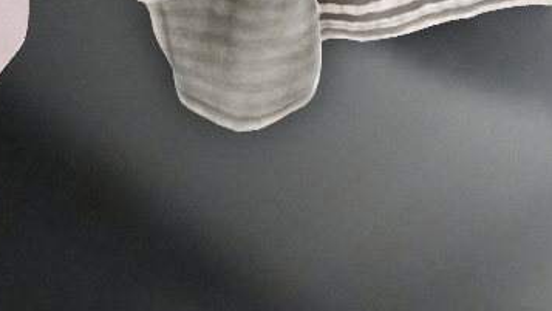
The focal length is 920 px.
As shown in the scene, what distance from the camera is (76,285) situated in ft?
1.204

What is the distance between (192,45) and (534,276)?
0.168 m

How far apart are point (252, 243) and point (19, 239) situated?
90mm

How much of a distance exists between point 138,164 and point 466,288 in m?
0.138

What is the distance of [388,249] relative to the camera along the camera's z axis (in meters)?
0.357

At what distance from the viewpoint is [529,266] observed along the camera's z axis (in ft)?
1.179

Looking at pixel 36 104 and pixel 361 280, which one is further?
pixel 361 280

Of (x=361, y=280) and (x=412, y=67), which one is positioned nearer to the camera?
(x=412, y=67)

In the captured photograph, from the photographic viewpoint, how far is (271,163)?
0.340 m

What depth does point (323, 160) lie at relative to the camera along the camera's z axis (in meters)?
0.339

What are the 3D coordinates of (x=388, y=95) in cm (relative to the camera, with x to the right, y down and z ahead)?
(4.0, -2.1, 32.7)

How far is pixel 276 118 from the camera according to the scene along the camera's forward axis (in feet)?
0.984

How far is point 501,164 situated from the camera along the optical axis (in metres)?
0.339

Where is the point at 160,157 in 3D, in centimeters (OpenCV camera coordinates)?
(-4.3, 0.1, 34.0)

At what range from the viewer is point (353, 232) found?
0.353 metres

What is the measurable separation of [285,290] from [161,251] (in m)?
0.051

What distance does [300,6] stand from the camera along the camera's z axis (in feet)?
0.906

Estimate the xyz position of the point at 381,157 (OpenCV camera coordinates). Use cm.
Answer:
(3.9, 0.1, 33.8)

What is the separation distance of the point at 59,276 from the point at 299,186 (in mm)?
103
